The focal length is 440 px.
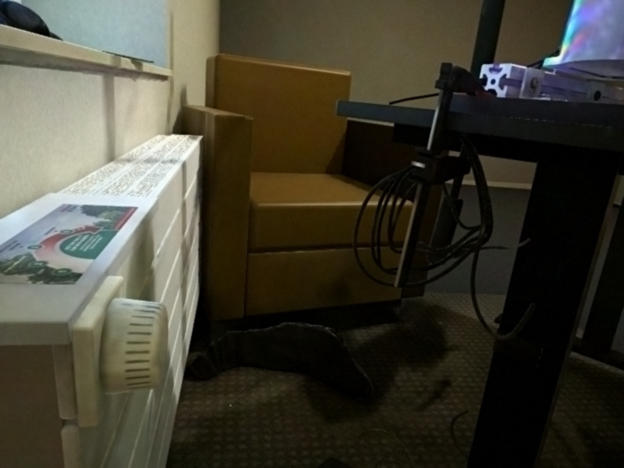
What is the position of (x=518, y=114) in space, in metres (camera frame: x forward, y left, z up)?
(0.479, -0.224, 0.130)

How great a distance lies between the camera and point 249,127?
1152 millimetres

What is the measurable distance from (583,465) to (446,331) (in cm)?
61.8

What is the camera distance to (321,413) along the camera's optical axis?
110.8 centimetres

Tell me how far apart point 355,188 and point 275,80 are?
0.517m

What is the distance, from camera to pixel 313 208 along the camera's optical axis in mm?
1292

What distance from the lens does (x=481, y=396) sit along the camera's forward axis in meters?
1.239

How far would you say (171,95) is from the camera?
143.5 centimetres

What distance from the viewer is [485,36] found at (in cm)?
80.6

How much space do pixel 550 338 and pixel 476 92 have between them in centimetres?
30.1

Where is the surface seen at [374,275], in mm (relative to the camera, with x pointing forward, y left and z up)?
(1464, -208, -138)

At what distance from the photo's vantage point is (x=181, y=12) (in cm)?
159.7

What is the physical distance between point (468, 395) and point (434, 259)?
0.830 meters

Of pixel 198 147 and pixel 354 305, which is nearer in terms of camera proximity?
pixel 198 147

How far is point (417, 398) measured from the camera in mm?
1201

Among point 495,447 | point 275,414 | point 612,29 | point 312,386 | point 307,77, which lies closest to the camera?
point 612,29

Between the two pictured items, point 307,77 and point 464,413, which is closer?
point 464,413

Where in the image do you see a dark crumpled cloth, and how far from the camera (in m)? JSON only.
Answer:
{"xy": [330, 351], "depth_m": 1.222}

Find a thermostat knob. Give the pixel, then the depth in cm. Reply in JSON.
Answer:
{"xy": [125, 360], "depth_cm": 27.7}
